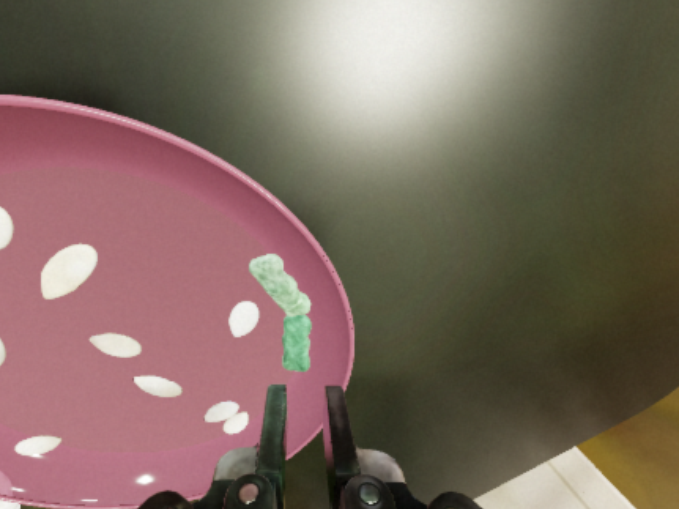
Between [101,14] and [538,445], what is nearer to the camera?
[101,14]

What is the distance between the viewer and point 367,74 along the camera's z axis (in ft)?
0.35

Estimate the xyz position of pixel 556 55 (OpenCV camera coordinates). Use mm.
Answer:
(66, -60, 124)

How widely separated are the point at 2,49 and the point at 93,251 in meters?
0.05

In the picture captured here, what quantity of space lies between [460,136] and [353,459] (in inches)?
4.41

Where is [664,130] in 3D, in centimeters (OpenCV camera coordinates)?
(12.1, -4.4, 15.1)

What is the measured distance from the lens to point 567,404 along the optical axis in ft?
0.78

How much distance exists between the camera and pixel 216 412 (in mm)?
141

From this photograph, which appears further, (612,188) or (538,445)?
(538,445)

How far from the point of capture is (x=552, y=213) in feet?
0.51

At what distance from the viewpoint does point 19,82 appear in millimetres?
80

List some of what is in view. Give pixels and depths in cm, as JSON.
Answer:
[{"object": "pale green sweet", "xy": [284, 284], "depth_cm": 11.5}]

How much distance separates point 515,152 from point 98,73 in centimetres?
13.9

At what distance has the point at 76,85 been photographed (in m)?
0.08

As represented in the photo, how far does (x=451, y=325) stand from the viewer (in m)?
0.17

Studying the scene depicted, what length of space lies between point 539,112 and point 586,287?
102 mm

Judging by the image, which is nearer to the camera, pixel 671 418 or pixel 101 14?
pixel 101 14

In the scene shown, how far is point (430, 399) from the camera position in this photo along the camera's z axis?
0.635 ft
